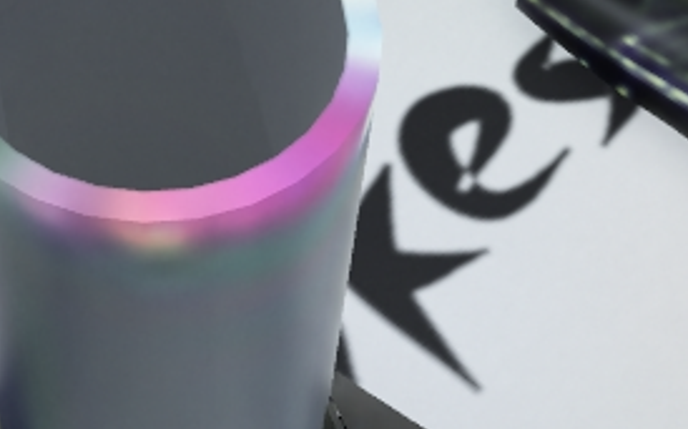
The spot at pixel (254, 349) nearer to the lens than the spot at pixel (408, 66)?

Yes.

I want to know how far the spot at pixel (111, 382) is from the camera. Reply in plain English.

That's 9.6 centimeters.

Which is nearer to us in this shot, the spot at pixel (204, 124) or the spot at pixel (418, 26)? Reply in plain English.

The spot at pixel (204, 124) is in front.

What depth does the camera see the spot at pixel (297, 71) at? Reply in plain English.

I'd estimate 10.3 centimeters.

